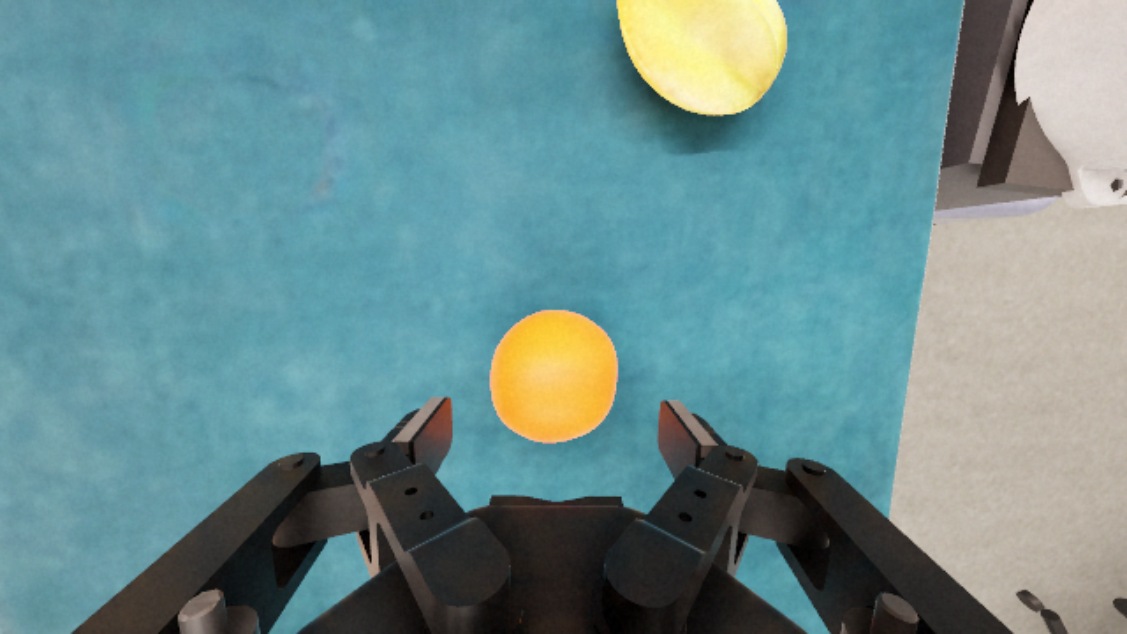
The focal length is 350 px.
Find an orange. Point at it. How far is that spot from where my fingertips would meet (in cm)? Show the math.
Where the fingertips would meet: at (555, 415), depth ≈ 14.9 cm
Orange: at (545, 375), depth ≈ 17.1 cm
Ahead = object depth - fingertip depth = 17.1 - 14.9 = 2.2 cm
Right of the fingertips ≈ -0.6 cm
Down from the fingertips ≈ -1.3 cm
Total distance = sqrt(ahead^2 + right^2 + down^2) = sqrt(2.2^2 + (-0.6)^2 + (-1.3)^2) = 2.6 cm
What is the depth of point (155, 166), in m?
0.22
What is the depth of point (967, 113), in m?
0.24
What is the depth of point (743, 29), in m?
0.16
